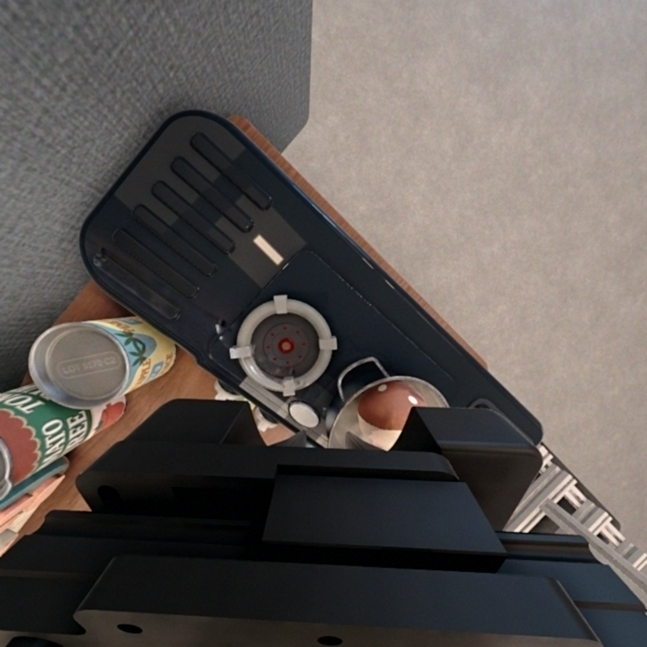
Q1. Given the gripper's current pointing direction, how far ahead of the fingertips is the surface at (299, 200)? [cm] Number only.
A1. 7.7

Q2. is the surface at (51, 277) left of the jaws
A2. yes

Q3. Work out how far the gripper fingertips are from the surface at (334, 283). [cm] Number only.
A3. 11.9

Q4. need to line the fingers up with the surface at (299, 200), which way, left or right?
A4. left

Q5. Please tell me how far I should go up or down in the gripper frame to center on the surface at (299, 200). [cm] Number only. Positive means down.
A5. -16.5

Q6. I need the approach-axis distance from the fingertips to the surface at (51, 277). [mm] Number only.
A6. 58

